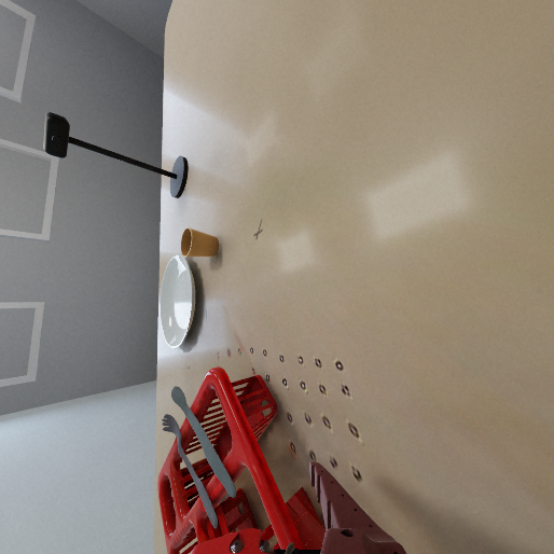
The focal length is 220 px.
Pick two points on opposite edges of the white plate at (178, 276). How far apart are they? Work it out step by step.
Actual span ~ 19.2 cm
Edges: (177, 254), (177, 347)
Span in pixels = 347 - 254 = 93 px
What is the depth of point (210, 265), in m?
0.407
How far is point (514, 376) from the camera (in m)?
0.123
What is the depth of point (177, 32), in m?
0.678
